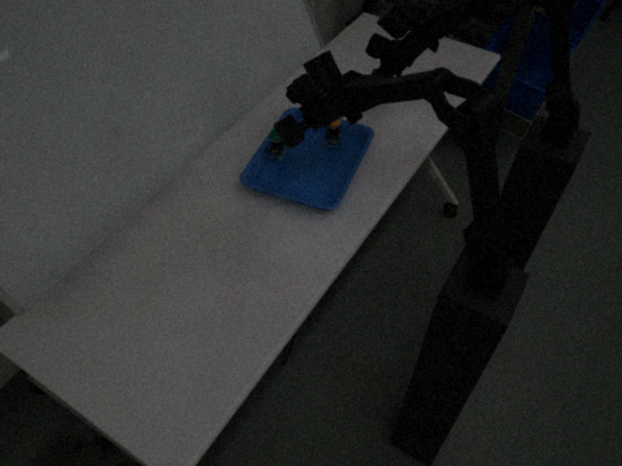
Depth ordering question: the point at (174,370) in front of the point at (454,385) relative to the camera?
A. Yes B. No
A.
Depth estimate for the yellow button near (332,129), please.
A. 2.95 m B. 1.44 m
B.
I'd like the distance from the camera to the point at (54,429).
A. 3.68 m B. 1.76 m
B.
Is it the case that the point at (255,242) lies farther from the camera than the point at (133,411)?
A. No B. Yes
B.
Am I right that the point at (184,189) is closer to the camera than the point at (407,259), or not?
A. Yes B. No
A.
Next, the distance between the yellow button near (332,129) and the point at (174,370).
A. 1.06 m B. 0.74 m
B.
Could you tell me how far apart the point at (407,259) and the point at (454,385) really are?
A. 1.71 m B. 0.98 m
B.
